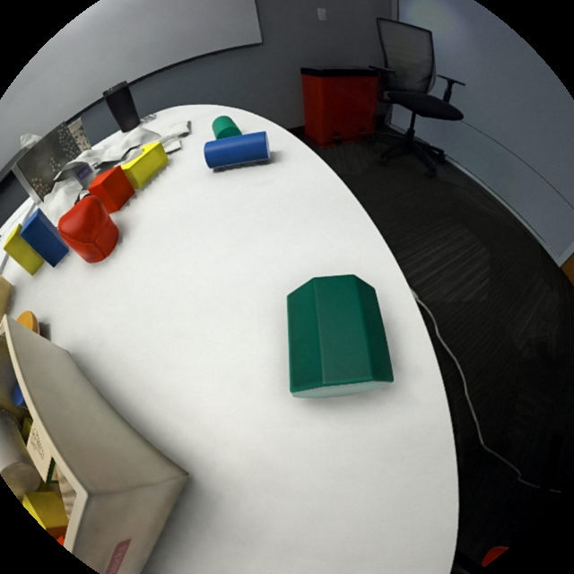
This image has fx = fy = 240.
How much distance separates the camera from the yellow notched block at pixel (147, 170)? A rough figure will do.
The estimated depth of the yellow notched block at pixel (147, 170) from the camera is 22 cm.
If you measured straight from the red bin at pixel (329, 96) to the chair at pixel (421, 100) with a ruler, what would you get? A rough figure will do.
The distance separating the red bin at pixel (329, 96) and the chair at pixel (421, 100) is roughly 62 cm.
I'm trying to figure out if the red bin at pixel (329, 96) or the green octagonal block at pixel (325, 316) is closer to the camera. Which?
In the comparison between the red bin at pixel (329, 96) and the green octagonal block at pixel (325, 316), the closer to the camera is the green octagonal block.
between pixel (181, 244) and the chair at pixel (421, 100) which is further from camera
Of pixel (181, 244) and the chair at pixel (421, 100), the one farther from the camera is the chair at pixel (421, 100).
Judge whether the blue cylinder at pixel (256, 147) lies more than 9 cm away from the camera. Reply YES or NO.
YES
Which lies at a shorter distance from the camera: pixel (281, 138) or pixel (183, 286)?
Of pixel (281, 138) and pixel (183, 286), the lower depth value goes to pixel (183, 286).
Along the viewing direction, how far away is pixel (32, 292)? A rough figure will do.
The distance between the camera and pixel (32, 292) comes out to 16 cm.
